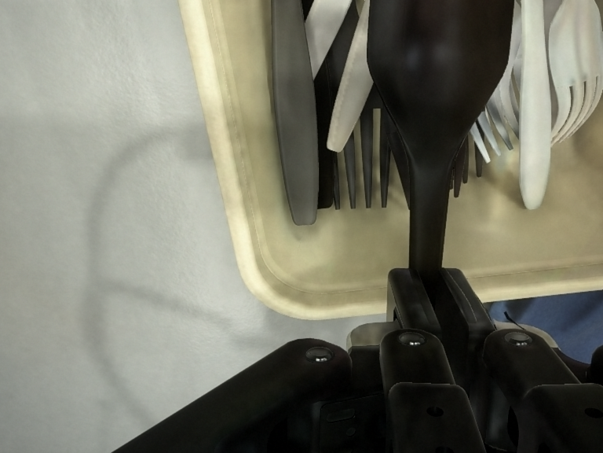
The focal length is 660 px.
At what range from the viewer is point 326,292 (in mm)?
227

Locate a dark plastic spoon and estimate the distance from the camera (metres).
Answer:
(433, 87), 0.162 metres

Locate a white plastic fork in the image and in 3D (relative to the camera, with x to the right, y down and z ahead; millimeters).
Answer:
[571,50], at (87, -56, 211)

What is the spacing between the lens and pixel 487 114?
0.764ft

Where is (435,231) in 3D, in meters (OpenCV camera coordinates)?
(0.033, 0.001, 0.162)

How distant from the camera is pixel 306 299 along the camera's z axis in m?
0.224

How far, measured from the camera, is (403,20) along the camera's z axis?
6.22 inches

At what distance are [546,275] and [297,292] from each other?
3.29 inches

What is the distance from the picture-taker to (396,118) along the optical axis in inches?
6.30

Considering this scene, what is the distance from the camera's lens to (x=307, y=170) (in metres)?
0.223

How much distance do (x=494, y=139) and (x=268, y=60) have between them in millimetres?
81

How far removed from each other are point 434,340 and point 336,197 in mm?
125

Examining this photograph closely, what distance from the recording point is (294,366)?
116 mm

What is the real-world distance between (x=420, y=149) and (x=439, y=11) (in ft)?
0.109

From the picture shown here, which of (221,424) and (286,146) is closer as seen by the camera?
(221,424)

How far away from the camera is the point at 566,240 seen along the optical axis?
22.7 centimetres

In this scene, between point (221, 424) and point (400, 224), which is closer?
point (221, 424)

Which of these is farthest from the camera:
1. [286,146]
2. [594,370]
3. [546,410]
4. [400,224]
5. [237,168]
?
[400,224]

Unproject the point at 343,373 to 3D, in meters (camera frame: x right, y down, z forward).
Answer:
(0.007, 0.026, 0.116)
